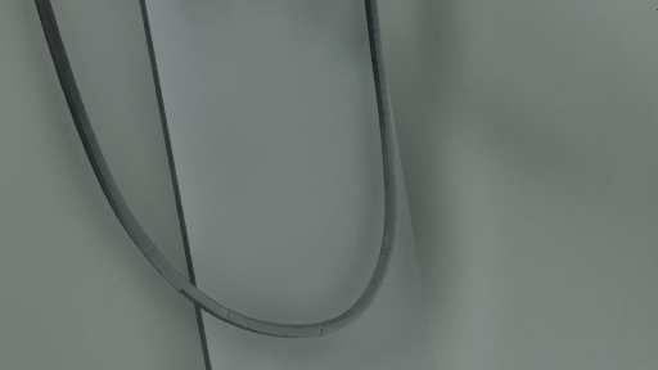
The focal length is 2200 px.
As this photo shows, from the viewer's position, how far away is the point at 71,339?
1.802 ft

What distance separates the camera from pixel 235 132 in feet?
1.999

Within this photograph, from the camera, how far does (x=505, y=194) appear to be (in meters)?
0.731

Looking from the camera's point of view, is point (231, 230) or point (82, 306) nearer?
point (82, 306)

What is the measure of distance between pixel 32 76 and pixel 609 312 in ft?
0.998

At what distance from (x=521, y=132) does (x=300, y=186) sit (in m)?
0.134

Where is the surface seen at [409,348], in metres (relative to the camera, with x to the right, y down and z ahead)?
(0.025, 0.050, 0.672)

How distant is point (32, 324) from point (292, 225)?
0.111 metres

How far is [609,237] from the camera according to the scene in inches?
31.06

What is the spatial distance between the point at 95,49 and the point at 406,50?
0.487 feet

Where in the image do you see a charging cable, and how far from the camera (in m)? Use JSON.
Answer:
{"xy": [43, 13], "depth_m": 0.543}

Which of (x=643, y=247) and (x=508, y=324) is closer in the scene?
(x=508, y=324)

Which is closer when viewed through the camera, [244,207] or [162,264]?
[162,264]

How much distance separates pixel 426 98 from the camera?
69.5 centimetres

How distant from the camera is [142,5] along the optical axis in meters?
0.582

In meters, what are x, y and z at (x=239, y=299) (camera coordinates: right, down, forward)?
(-0.025, 0.032, 0.605)

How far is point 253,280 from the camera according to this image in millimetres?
611

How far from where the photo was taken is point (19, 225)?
53.7cm
